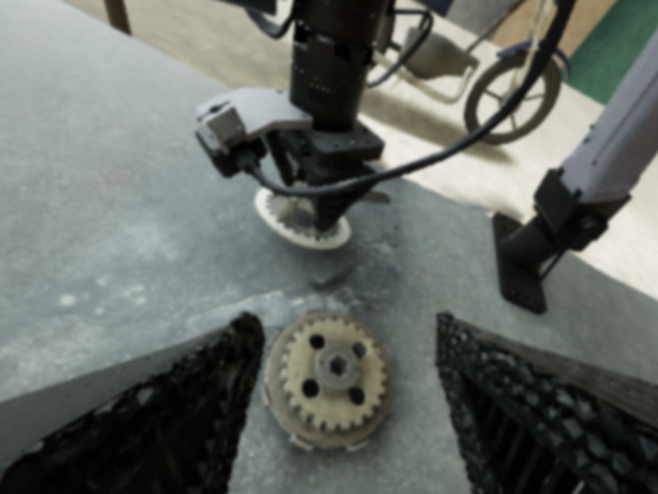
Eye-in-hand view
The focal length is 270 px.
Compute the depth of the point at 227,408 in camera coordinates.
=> about 73 mm
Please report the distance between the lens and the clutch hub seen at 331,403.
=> about 197 mm
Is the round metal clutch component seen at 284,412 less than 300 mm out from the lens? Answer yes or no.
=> yes
